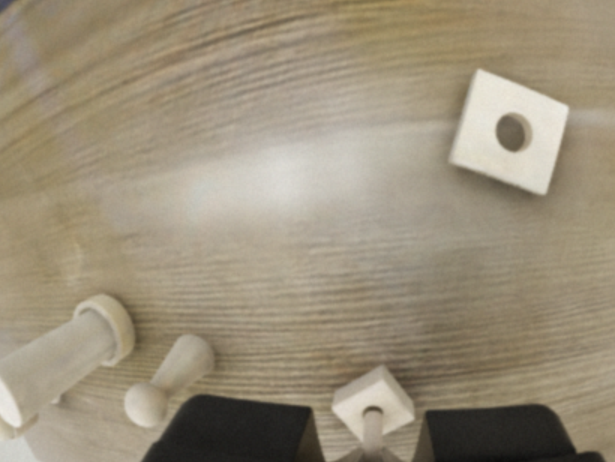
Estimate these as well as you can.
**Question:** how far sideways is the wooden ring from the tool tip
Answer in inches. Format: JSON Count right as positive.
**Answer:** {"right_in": -5.3}

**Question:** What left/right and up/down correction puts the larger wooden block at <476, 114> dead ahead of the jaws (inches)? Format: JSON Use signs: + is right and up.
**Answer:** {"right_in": 1.6, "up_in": 5.4}

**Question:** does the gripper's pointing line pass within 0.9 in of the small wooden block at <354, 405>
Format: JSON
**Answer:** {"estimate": true}

